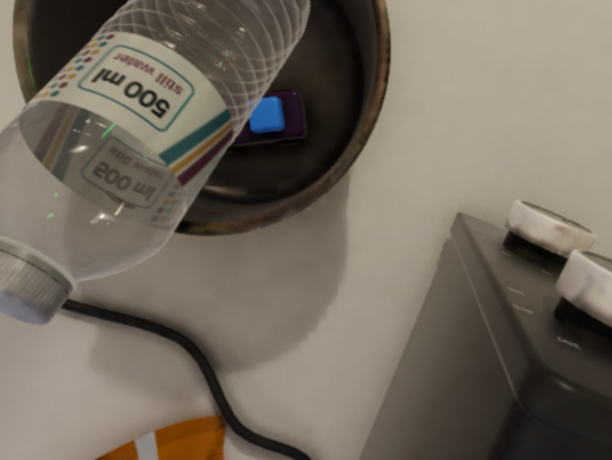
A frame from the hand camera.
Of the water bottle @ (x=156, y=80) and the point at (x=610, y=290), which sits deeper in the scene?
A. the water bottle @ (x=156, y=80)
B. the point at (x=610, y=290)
A.

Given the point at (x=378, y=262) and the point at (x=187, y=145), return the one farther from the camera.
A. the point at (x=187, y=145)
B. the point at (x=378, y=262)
B.

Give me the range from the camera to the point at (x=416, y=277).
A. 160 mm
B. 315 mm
B.

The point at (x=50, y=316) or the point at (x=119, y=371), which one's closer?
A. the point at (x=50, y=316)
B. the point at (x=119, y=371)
A.

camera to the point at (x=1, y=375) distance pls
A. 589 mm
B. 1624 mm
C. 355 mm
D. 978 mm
C.

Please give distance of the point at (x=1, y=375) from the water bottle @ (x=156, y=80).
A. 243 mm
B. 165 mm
A.

